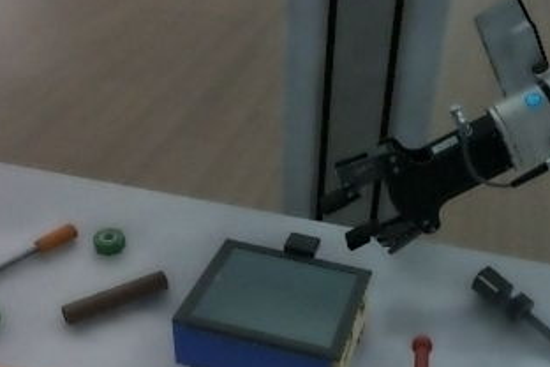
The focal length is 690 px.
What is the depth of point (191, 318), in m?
0.491
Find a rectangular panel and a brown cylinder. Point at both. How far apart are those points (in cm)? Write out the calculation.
Rectangular panel: at (247, 325), depth ≈ 49.3 cm
Brown cylinder: at (122, 297), depth ≈ 57.1 cm
Gap in the image plane ≈ 11.9 cm
Depth gap = 57.1 - 49.3 = 7.8 cm
Total distance = √(gap in the image plane² + depth gap²) = √(11.9² + 7.8²) = 14.2 cm
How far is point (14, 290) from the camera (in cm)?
58.3
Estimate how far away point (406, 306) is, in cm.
61.9
